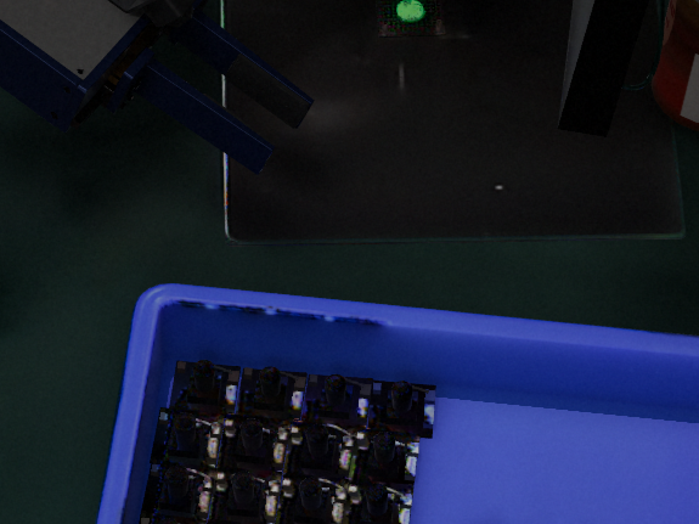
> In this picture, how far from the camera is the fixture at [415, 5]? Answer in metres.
2.33
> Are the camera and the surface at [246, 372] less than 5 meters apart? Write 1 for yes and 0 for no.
1
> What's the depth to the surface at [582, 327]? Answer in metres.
2.12
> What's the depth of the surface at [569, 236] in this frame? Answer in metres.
2.23
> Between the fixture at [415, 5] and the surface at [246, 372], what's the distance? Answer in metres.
0.30
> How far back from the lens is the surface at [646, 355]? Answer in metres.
2.11
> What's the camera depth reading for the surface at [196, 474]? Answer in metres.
2.12
